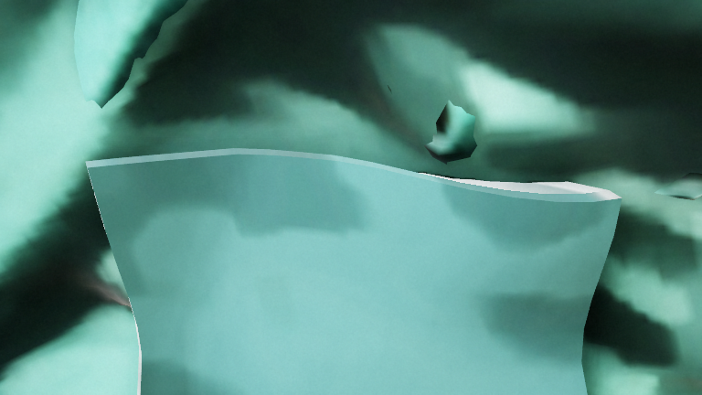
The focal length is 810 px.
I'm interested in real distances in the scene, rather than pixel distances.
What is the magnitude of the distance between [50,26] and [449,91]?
1.49 inches

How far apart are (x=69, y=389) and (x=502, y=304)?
5.7cm

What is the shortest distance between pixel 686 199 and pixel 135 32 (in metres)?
0.048

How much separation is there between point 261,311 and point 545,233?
0.090 ft

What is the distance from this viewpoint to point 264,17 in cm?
7.0

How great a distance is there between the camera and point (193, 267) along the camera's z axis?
0.075 metres

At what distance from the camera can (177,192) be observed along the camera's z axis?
0.071 metres

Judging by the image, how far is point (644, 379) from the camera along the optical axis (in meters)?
0.075

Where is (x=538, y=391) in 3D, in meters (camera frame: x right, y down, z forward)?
(0.016, 0.017, 0.070)

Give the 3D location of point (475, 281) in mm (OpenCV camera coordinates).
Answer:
(10, 7, 66)

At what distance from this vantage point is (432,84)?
0.207 feet

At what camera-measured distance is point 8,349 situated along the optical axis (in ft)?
0.311

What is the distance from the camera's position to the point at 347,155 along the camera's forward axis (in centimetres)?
7.4

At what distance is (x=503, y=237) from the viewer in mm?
63

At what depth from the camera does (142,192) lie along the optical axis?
70 mm

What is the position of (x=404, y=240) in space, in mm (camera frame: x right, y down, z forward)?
(4, 4, 68)

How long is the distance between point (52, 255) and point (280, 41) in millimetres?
35
